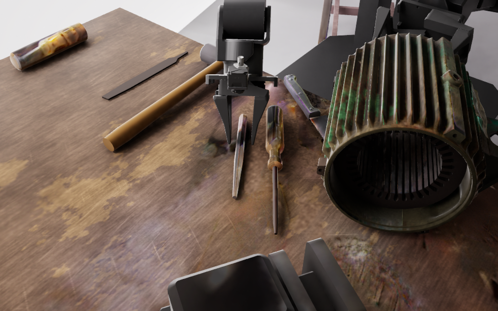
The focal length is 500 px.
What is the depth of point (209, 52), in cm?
89.9
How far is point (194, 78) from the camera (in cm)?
84.5
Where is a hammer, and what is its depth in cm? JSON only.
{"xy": [117, 140], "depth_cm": 73.7}
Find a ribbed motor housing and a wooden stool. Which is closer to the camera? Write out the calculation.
Ribbed motor housing: at (409, 146), depth ≈ 70.3 cm
Wooden stool: at (334, 8), depth ≈ 206.0 cm
Depths: 70.3 < 206.0
Closer: ribbed motor housing
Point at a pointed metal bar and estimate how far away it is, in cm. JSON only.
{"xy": [240, 129], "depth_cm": 76.9}
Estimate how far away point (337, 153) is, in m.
0.565
